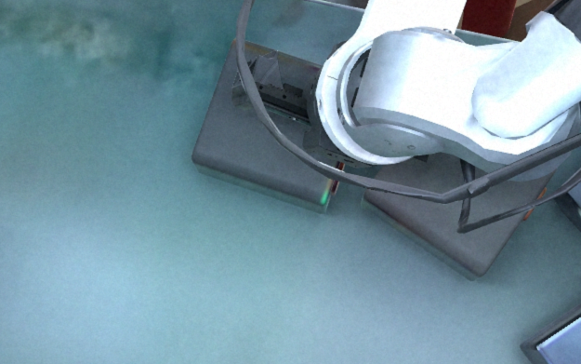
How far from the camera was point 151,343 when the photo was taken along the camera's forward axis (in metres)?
0.784

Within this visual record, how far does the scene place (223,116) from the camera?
749 millimetres

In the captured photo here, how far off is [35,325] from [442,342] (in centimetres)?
27.4

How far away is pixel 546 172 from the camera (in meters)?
0.541

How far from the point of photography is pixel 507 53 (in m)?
0.522

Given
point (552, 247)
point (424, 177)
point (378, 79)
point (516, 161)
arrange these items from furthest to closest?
point (552, 247) → point (424, 177) → point (378, 79) → point (516, 161)

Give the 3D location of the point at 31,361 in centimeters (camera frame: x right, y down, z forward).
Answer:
(-17.5, 12.1, 78.3)

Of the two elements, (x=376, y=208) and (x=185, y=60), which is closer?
(x=376, y=208)

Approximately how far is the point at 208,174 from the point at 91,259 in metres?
0.100

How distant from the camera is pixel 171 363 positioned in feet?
2.565

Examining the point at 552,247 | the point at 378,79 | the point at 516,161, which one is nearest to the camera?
the point at 516,161

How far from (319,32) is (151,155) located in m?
0.145

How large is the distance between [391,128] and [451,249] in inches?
8.69

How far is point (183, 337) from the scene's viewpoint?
30.88 inches

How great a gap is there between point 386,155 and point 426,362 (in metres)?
0.248

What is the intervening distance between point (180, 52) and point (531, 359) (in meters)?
0.317

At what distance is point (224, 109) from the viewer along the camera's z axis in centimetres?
75.0

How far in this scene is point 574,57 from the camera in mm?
505

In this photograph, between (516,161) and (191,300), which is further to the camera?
(191,300)

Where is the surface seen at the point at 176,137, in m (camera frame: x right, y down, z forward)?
(-0.079, -0.031, 0.805)

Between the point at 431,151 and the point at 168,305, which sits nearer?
the point at 431,151

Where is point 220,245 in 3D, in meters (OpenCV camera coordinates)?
(-0.048, 0.043, 0.793)

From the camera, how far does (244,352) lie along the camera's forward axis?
782 millimetres
